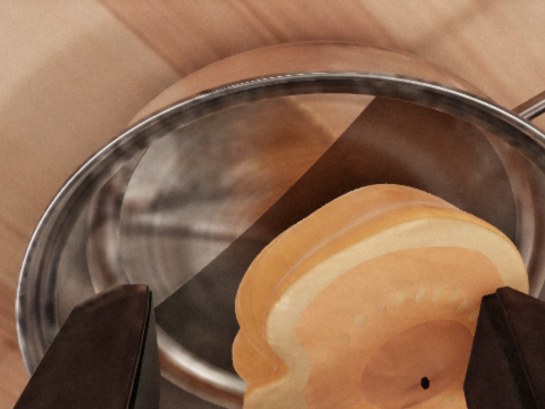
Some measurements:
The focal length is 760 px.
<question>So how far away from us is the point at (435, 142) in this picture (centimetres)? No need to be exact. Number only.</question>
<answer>14</answer>
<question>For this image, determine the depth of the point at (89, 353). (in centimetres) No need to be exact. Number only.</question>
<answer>11</answer>
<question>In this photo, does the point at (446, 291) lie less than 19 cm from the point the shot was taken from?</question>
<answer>yes</answer>
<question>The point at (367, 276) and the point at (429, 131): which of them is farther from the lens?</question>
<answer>point at (429, 131)</answer>
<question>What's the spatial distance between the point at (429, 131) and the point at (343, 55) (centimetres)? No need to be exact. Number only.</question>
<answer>3</answer>
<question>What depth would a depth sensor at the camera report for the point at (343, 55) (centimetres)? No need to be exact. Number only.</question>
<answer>12</answer>
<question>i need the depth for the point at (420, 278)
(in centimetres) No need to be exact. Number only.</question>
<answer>12</answer>
